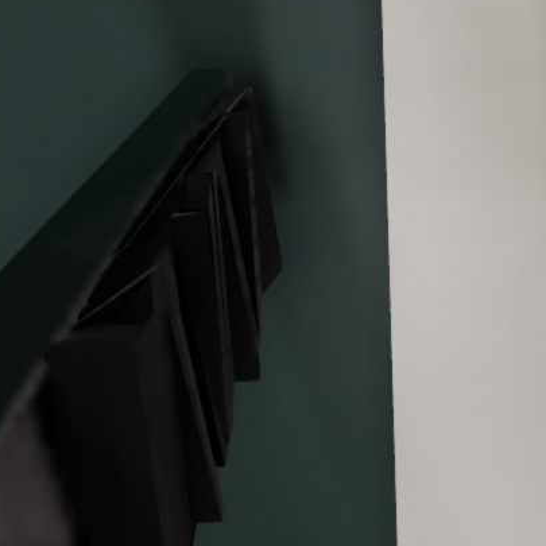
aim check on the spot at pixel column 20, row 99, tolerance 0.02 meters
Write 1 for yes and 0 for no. 0
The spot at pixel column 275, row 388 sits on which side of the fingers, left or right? left
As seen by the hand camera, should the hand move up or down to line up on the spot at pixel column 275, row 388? down
